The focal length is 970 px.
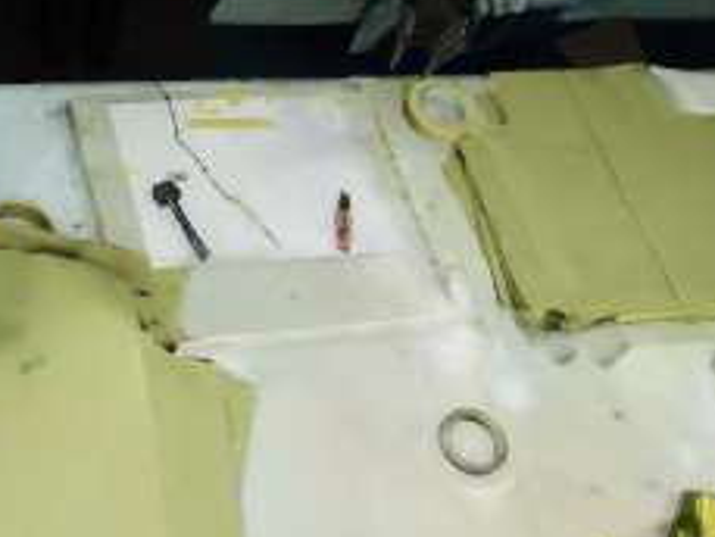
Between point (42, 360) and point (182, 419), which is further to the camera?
point (182, 419)

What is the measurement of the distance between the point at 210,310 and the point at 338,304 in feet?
0.56

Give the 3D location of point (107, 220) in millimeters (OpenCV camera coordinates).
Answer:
(-310, -64, 1188)

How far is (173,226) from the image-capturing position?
4.001ft

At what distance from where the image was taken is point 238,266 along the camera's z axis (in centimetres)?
122.6

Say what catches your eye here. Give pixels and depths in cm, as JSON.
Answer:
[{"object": "yellowish rectangular sheets", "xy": [607, 179], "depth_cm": 158.0}, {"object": "white card", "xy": [285, 188], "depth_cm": 132.4}]

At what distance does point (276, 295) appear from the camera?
122.4 centimetres

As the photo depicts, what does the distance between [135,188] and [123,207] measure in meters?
0.04

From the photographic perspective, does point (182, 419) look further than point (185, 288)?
No

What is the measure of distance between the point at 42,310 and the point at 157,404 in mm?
166

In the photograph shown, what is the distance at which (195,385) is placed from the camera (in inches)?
43.77

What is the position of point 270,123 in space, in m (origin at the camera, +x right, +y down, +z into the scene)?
(-0.125, -0.202, 1.378)

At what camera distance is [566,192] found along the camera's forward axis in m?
1.53

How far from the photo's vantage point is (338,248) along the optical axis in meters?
1.29

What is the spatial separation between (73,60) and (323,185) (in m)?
0.87

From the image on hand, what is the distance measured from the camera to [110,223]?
1.19m

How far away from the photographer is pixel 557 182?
5.046ft
